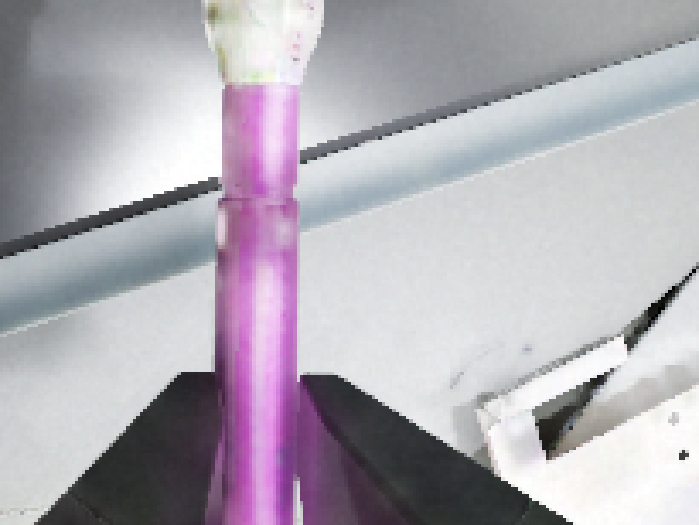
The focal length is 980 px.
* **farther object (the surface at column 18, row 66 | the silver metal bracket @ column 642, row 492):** The silver metal bracket @ column 642, row 492
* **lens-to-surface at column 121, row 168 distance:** 16.0 cm
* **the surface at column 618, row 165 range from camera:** 26.6 cm
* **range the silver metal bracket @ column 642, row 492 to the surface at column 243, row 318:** 19.0 cm
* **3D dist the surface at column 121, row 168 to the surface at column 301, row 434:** 7.1 cm
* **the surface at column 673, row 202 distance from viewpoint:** 27.5 cm
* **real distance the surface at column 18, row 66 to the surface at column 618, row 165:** 16.6 cm
